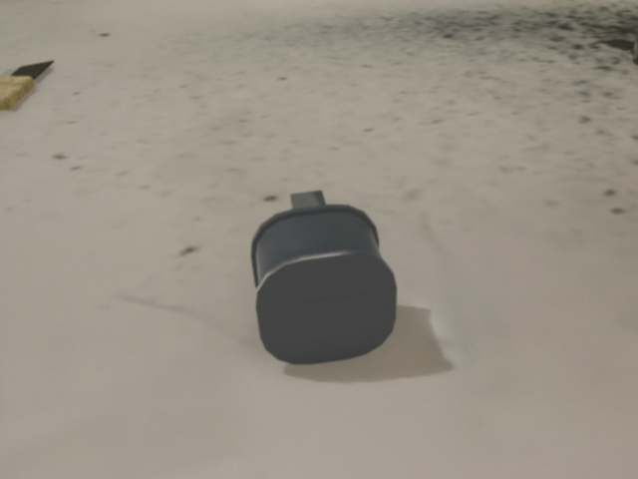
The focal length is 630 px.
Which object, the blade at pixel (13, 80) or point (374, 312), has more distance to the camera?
It's the blade at pixel (13, 80).
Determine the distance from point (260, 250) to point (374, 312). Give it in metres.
roughly 0.029 m
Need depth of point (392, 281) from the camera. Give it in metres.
It's roughly 0.137 m from the lens.
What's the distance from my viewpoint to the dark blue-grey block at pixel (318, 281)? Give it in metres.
The depth is 0.134 m.
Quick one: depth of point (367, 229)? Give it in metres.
It's about 0.146 m away.
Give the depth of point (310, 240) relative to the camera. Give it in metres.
About 0.137 m.
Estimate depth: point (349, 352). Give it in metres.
Roughly 0.148 m from the viewpoint.
